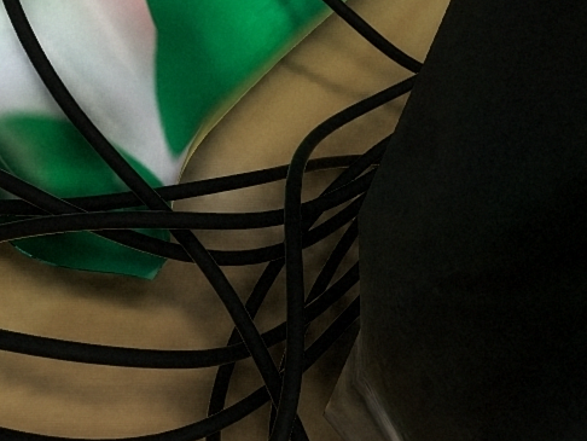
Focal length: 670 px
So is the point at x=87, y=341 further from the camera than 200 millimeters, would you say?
No.
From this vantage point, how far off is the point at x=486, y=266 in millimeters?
65 millimeters.
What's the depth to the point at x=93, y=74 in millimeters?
139 millimeters.
